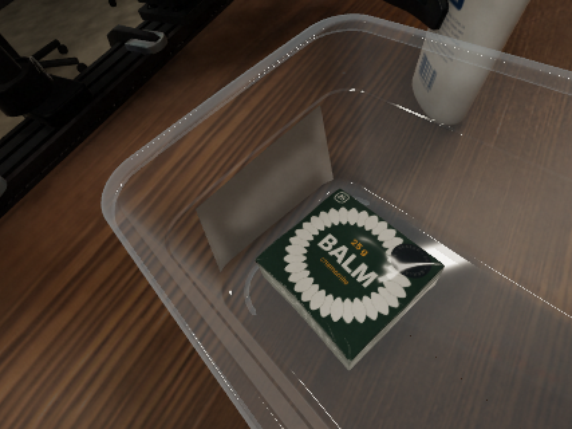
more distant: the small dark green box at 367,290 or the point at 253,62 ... the point at 253,62
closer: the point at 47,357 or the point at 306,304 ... the point at 306,304
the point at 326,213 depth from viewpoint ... 0.171 m
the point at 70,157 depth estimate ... 0.274 m
